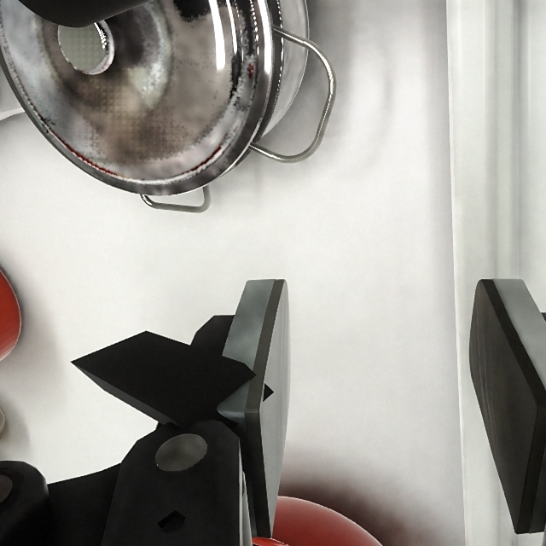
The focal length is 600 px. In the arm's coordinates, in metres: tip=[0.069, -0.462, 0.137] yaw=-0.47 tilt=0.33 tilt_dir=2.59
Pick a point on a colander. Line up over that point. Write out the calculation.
Colander: at (319, 136)
Going straight down, the gripper lands at: (458, 188)
Gap right in the image ≈ -0.040 m
Gap up in the image ≈ 0.015 m
Image right, in the arm's axes = (cos(yaw), sin(yaw)) = (cos(-0.47), sin(-0.47)) = (0.892, -0.453)
Image up, in the arm's axes = (-sin(yaw), cos(yaw)) = (0.453, 0.892)
Move = gap right * image right + gap up * image up = -0.040 * (0.892, -0.453) + 0.015 * (0.453, 0.892) = (-0.029, 0.032) m
New position = tip + move = (0.069, -0.462) + (-0.029, 0.032) = (0.040, -0.430) m
Length of the move = sqrt((-0.029)^2 + 0.032^2) = 0.043 m
Lined up before the move (within 0.02 m)? 0.043 >= 0.02, so no
